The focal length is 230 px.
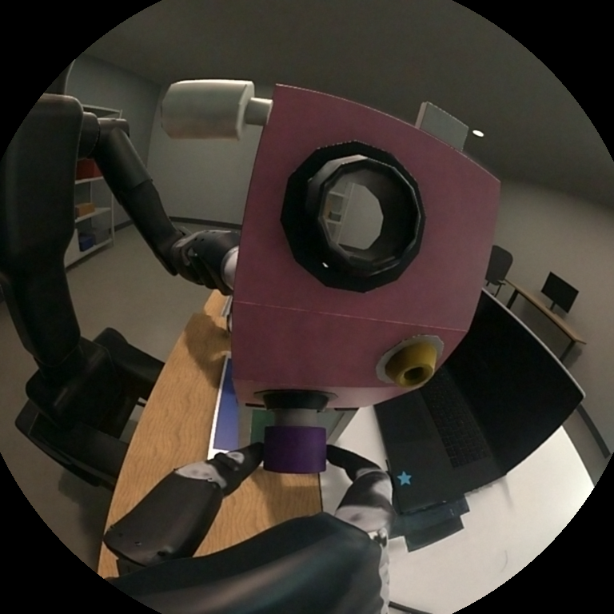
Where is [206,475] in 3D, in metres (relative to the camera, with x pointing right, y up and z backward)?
(-0.045, -0.076, -0.080)

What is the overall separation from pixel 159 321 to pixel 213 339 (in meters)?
1.34

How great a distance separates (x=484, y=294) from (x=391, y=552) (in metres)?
0.39

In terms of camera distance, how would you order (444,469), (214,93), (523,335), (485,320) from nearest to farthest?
(214,93) → (523,335) → (444,469) → (485,320)

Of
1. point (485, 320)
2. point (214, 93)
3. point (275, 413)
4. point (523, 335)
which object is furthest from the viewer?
point (485, 320)

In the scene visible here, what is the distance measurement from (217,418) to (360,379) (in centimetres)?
25.1

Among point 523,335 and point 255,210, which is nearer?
point 255,210

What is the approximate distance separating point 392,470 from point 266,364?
28.7 cm

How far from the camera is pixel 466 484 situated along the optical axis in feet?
0.74

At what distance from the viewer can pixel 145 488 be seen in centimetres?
16.8

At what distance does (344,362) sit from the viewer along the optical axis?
0.10m

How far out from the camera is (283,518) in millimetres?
188

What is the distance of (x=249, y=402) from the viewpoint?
0.514 ft

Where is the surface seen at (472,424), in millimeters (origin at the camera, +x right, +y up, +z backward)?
(318, -226, -332)

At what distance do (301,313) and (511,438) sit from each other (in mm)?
433

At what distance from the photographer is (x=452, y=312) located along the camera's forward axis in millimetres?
88

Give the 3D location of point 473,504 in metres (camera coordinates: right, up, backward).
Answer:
(0.259, -0.306, -0.203)

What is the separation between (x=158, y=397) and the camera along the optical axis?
0.28 meters

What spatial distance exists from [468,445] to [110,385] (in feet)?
2.62

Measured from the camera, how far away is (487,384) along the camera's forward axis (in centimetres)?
32.0

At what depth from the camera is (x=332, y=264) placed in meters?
0.07

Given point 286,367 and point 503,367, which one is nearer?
point 286,367

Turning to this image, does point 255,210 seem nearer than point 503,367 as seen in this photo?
Yes
